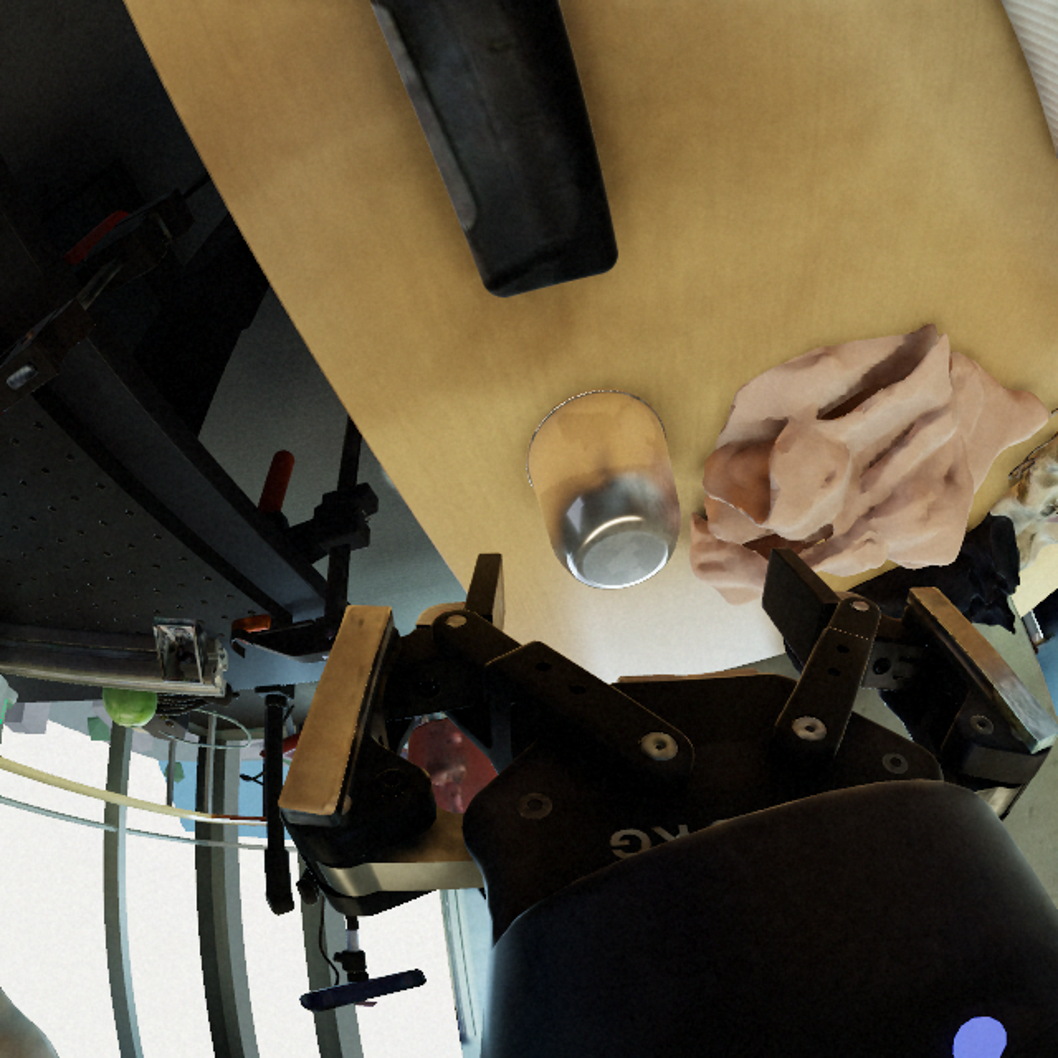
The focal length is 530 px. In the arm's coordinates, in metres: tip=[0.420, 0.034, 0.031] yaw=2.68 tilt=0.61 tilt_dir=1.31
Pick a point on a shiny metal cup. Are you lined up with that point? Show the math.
Shiny metal cup: at (612, 445)
Going straight down, the gripper lands at: (582, 382)
Error right in the picture ≈ 0.008 m
Error up in the picture ≈ -0.011 m
Picture right, in the arm's axes = (cos(yaw), sin(yaw)) = (cos(2.68), sin(2.68)) = (-0.895, 0.445)
Picture up, in the arm's axes = (-sin(yaw), cos(yaw)) = (-0.445, -0.895)
Move = error right × picture right + error up × picture up = 0.008 × (-0.895, 0.445) + (-0.011) × (-0.445, -0.895) = (-0.002, 0.013) m
New position = tip + move = (0.420, 0.034) + (-0.002, 0.013) = (0.418, 0.047) m
Distance to move = √((-0.002)² + 0.013²) = 0.013 m
Lined up (within 0.02 m)? 0.013 < 0.02, so yes
